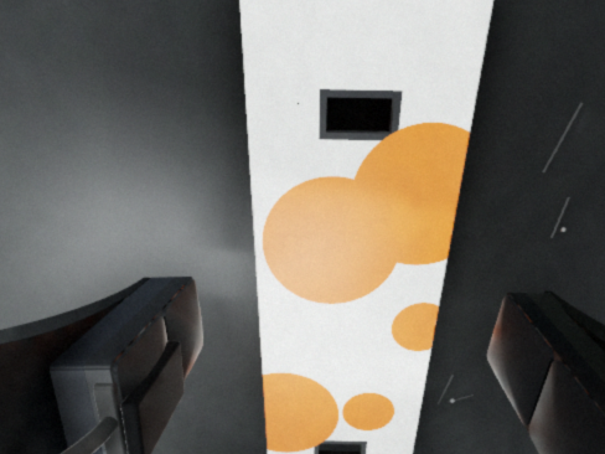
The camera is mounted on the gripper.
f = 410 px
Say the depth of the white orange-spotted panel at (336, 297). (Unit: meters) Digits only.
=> 0.106
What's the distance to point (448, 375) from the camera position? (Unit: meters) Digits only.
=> 0.139
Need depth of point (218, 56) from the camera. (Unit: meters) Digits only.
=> 0.106
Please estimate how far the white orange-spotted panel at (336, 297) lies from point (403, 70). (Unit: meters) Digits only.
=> 0.055
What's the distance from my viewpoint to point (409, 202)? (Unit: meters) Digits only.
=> 0.095
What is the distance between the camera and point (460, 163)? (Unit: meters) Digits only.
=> 0.092
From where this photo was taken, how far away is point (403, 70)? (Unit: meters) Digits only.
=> 0.086
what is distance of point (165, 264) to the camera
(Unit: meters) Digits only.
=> 0.128
